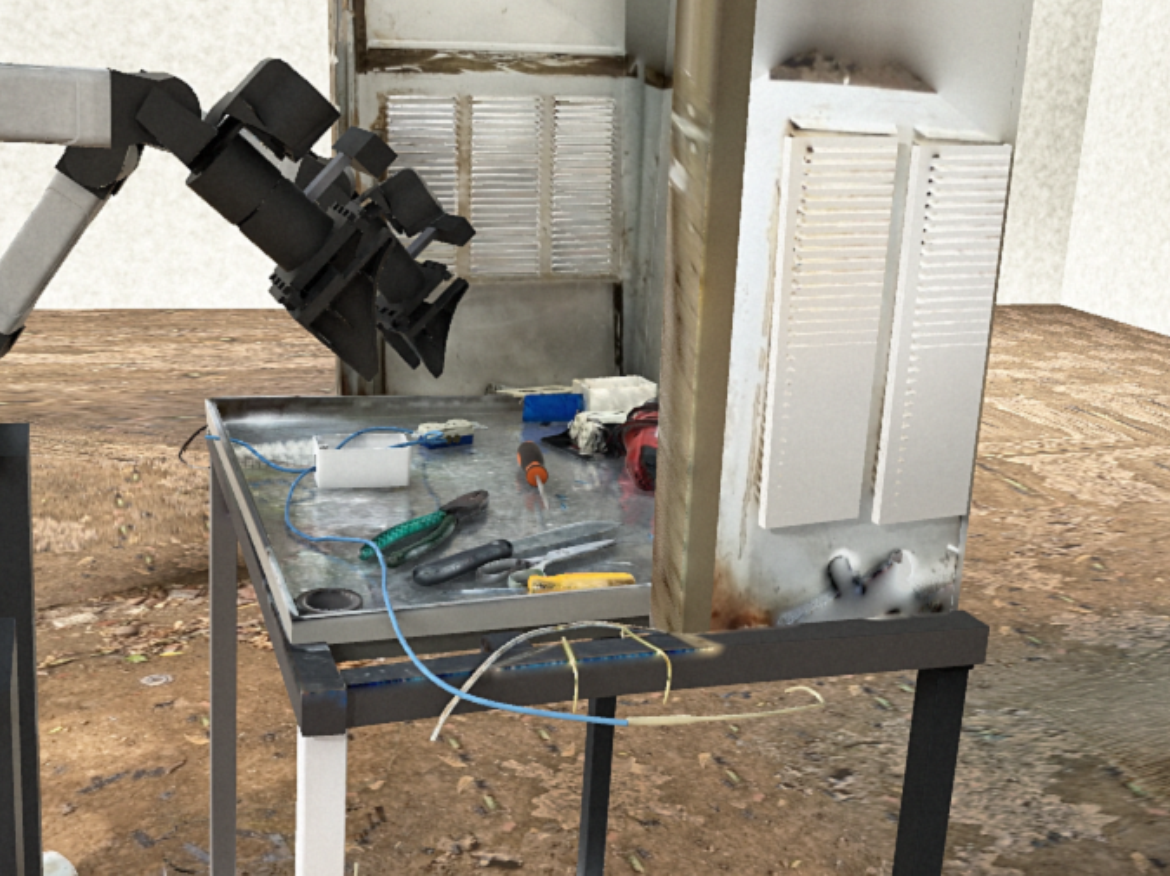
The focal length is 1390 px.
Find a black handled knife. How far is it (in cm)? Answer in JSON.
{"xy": [441, 573], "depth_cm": 128.2}
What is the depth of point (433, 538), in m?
1.374
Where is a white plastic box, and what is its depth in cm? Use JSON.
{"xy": [367, 453], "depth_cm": 154.0}
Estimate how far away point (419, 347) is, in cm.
164.1
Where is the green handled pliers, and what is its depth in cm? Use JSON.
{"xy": [479, 503], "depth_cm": 148.0}
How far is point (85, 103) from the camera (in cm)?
100.3
